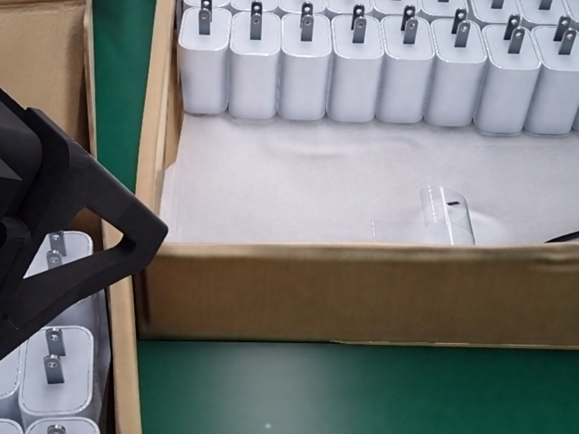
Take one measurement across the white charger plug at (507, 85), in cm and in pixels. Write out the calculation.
Real size ≈ 6.3 cm
Edges: (502, 132), (515, 14)
Apparent size = √((515 - 502)² + (132 - 14)²) = 119 px
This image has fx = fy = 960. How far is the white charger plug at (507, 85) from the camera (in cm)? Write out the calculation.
Depth = focal length · real size / apparent size = 960 · 6.3 / 119 = 50.8 cm
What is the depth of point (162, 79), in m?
0.468
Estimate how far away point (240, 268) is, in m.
0.398
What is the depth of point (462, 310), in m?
0.414
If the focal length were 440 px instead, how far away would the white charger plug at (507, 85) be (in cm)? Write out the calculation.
Depth = focal length · real size / apparent size = 440 · 6.3 / 119 = 23.3 cm
